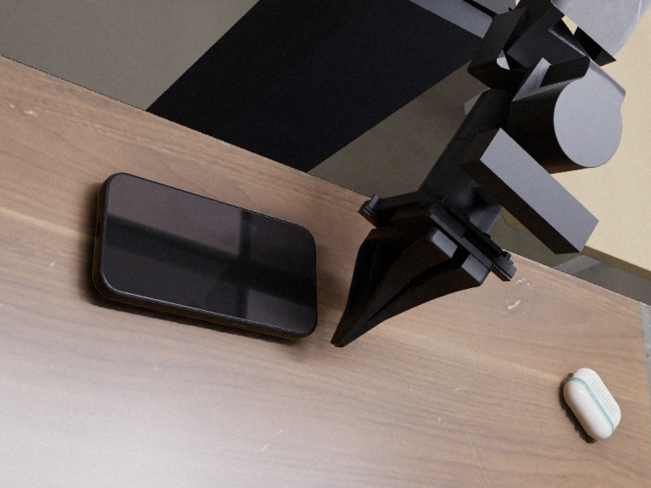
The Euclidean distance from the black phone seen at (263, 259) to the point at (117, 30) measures 1.249 m.
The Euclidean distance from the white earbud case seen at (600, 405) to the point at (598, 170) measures 0.705 m.
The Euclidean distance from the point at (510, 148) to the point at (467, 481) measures 0.299 m.
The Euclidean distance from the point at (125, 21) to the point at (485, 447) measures 1.306 m.
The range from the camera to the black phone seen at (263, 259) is 0.698 m.
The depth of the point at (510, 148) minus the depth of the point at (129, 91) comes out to -1.204 m.
